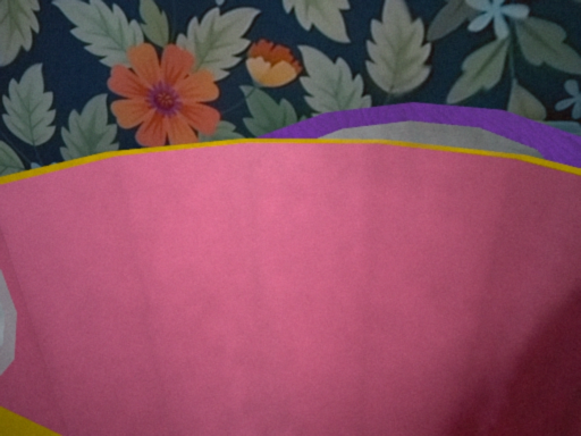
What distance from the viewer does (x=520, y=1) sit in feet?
1.425

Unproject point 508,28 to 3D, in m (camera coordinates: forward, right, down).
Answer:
(0.444, 0.143, -0.124)

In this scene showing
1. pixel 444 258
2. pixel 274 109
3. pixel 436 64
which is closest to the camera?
pixel 444 258

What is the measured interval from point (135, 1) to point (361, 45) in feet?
0.535

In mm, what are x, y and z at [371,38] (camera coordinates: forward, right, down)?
(465, 56, -123)

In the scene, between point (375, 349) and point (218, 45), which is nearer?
point (375, 349)

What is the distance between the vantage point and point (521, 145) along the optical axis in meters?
0.295

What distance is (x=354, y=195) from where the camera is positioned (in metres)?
0.117

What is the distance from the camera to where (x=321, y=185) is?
0.117 m

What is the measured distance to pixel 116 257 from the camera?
106mm

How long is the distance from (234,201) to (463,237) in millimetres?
39

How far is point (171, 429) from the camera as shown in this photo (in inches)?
4.47

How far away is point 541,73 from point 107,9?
1.006 feet

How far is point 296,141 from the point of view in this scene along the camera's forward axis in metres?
0.118

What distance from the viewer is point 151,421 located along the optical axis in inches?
4.34

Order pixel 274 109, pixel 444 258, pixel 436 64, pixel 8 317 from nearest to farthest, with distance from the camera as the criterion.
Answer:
pixel 8 317 < pixel 444 258 < pixel 436 64 < pixel 274 109

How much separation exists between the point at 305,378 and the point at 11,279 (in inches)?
2.13

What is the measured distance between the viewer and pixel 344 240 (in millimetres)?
118

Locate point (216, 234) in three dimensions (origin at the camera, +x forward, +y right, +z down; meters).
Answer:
(0.115, -0.013, 0.003)

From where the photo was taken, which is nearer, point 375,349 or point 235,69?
point 375,349

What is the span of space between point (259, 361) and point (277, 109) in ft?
1.308

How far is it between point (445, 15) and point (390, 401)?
0.379m
